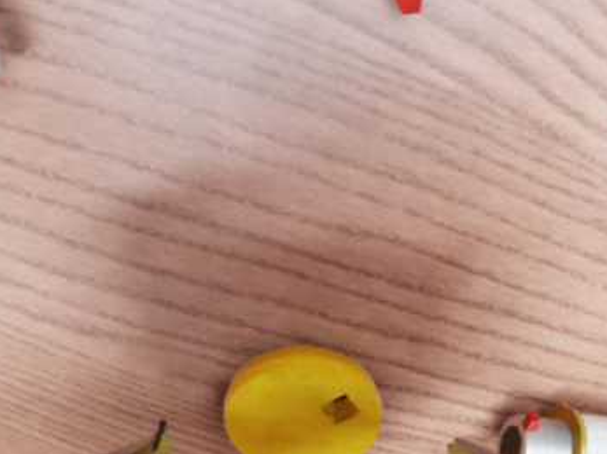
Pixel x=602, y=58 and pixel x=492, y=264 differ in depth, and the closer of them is pixel x=602, y=58.
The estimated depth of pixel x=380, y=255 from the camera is 17.6 centimeters.
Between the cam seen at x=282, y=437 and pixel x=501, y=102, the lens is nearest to pixel x=501, y=102.
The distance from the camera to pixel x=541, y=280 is 17.9 centimeters.
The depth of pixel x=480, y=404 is 20.4 centimeters.
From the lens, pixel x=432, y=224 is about 17.1 centimeters away.
